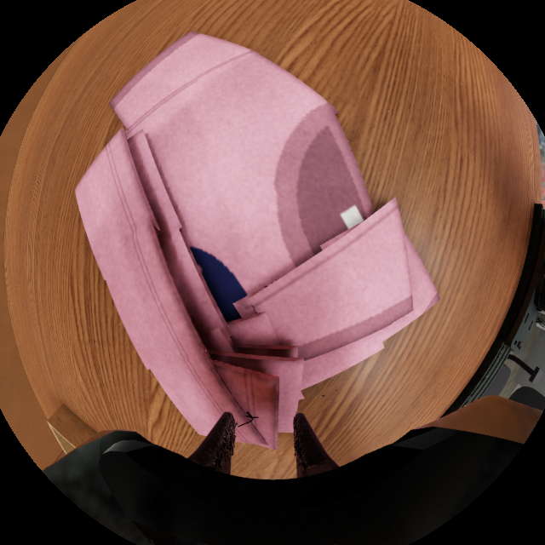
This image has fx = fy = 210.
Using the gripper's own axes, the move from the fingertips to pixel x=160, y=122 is 7.7 centimetres left, 17.2 centimetres up and 7.5 centimetres forward.
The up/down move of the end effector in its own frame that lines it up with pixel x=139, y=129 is 17.1 centimetres up.
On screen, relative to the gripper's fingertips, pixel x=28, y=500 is lower.
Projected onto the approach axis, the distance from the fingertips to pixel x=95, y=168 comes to 5.4 centimetres.
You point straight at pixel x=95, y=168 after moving 12.2 centimetres left and 14.2 centimetres up.
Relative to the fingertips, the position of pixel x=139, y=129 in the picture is higher.
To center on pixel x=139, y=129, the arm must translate left.
